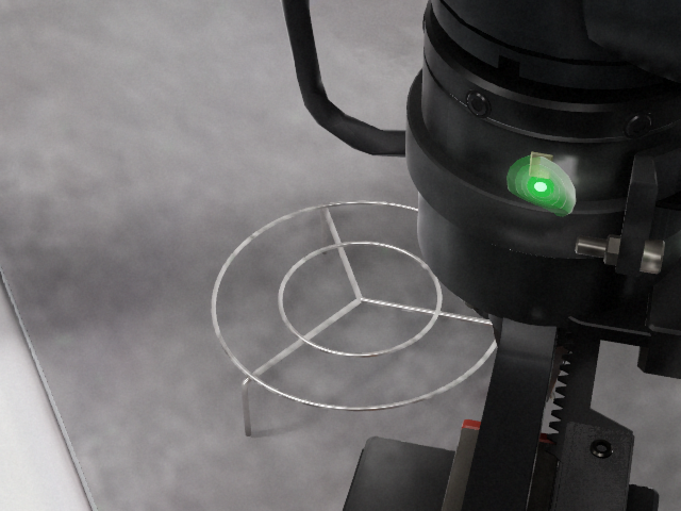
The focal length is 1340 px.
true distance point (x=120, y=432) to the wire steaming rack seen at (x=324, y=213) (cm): 11.9
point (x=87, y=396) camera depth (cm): 50.7
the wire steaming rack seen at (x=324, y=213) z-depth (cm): 53.7
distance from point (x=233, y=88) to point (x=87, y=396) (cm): 20.1
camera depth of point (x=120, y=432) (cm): 49.3
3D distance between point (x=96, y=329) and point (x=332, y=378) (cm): 9.8
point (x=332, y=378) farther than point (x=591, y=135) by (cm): 27.4
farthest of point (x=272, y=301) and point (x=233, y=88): point (x=233, y=88)
